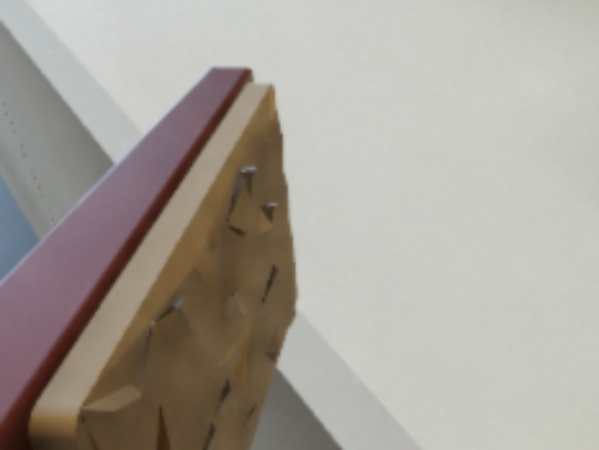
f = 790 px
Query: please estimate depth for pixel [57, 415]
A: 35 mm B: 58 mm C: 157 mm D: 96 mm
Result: A
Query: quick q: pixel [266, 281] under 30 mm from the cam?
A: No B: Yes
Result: A
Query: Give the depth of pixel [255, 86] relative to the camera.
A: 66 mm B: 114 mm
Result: A
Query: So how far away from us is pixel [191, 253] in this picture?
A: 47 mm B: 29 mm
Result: A
